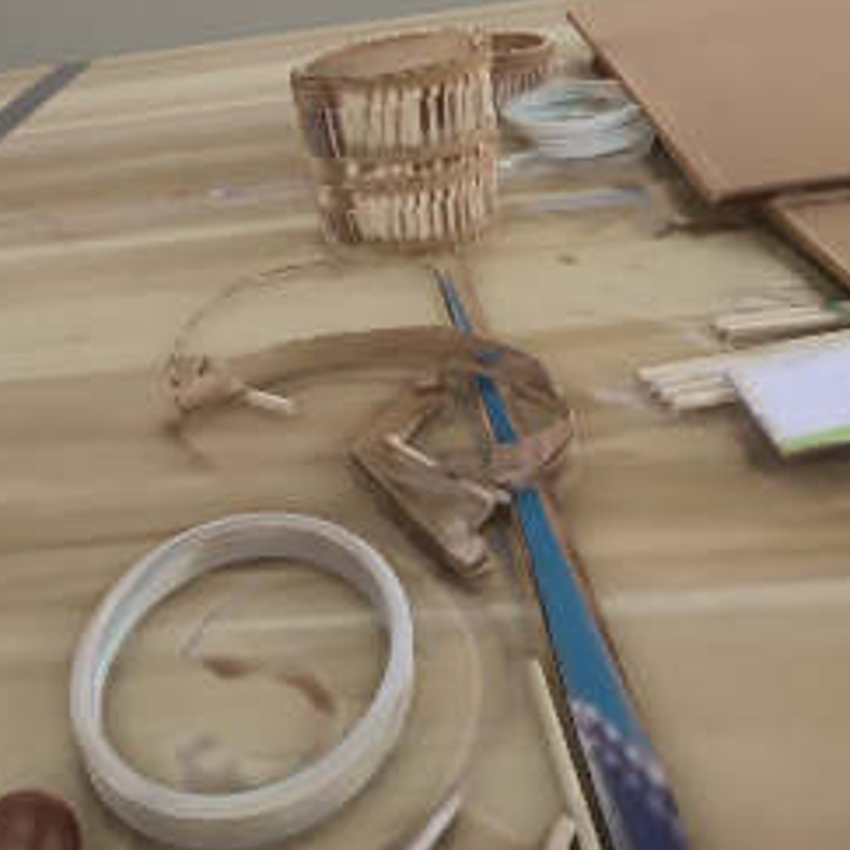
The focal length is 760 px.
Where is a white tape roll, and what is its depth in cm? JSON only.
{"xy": [138, 802], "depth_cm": 17.4}
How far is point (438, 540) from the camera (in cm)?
22.9
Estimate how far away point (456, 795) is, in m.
0.170
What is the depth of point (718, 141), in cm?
40.1
